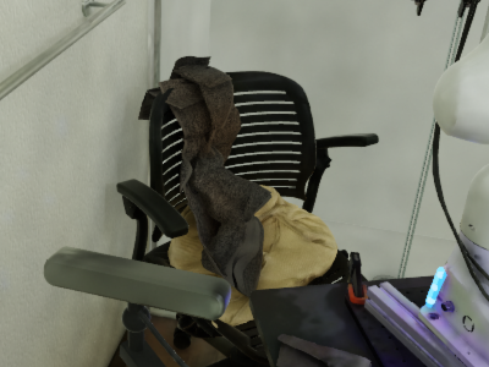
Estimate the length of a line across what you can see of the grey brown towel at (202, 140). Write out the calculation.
Real size ~ 50.9 cm
Edge pixels: (172, 69), (260, 271)
Size in the image = sqrt((260 - 172)**2 + (271 - 69)**2) = 220 px
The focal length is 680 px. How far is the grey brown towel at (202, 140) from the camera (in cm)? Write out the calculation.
Depth = focal length * real size / size in the image = 680 * 50.9 / 220 = 157.3 cm
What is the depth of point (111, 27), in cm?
148.0
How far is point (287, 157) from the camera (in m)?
1.730
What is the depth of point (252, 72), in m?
1.671
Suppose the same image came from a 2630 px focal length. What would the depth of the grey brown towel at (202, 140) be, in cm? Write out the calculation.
Depth = focal length * real size / size in the image = 2630 * 50.9 / 220 = 608.5 cm
